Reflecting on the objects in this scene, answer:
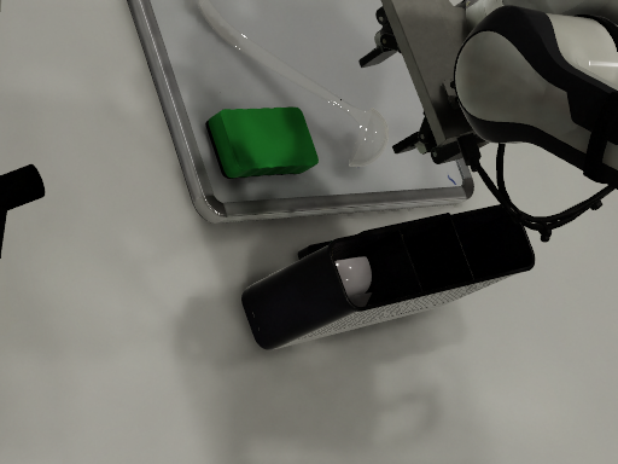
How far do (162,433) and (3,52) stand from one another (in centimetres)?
33.0

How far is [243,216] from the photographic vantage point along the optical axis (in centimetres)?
208.4

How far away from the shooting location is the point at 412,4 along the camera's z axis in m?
1.91

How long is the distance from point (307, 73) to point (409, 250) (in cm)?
19.6

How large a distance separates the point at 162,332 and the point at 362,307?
0.532 ft

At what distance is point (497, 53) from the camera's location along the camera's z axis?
69.56 inches

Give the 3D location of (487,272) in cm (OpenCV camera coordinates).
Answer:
(15.9, 3.6, 220.9)

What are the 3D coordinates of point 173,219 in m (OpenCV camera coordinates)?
(-0.112, -0.010, 2.042)

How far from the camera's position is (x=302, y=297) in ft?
6.60

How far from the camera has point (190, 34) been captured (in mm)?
2127

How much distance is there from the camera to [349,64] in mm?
2265

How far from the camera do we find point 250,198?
2100mm

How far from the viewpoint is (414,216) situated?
226.4cm

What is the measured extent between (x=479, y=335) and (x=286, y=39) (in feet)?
1.06

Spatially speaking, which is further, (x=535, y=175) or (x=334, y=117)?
(x=535, y=175)

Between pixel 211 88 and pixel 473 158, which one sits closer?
pixel 473 158

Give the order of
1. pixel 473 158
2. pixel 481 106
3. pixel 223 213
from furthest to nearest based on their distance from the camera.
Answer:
pixel 223 213 → pixel 473 158 → pixel 481 106
